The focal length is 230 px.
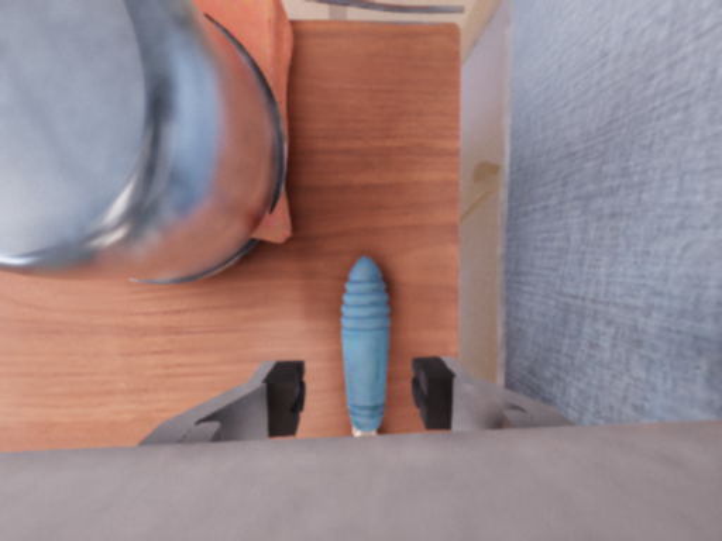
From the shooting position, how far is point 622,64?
140 mm

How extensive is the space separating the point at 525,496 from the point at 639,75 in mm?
221

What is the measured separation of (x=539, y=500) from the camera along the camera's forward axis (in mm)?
28

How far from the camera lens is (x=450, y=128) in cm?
11.2

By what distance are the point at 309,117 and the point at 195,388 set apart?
14.5cm

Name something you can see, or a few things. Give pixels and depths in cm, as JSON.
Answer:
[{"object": "blue handled fork", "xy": [367, 321], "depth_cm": 10.0}]

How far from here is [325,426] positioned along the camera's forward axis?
12.1 cm

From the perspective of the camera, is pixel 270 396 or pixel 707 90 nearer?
pixel 270 396

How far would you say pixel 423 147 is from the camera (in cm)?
11.2

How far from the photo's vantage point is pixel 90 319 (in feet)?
0.361

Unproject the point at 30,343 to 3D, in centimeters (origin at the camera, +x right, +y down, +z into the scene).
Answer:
(-15.9, 3.5, 11.0)

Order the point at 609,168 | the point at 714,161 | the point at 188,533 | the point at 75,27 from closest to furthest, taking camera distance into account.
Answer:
the point at 188,533, the point at 75,27, the point at 714,161, the point at 609,168

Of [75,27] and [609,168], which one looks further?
[609,168]

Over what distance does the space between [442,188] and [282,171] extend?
0.076 m

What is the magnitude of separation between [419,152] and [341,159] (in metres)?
0.038

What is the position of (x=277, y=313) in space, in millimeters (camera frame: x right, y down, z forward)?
(-42, 22, 115)

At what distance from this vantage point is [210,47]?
0.216 ft

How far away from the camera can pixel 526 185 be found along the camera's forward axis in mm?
203
